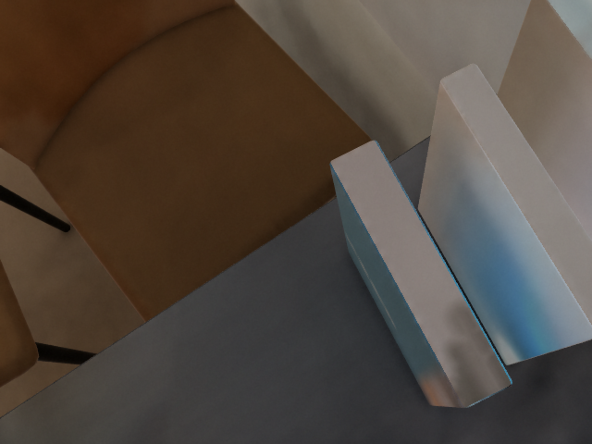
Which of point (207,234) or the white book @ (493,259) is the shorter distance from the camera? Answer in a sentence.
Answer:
In the comparison between point (207,234) and the white book @ (493,259), the closer to the camera is the white book @ (493,259).
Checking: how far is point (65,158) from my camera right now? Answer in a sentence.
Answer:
The estimated depth of point (65,158) from the camera is 0.932 meters.
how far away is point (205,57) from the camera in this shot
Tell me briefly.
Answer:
The camera is separated from point (205,57) by 0.944 meters.
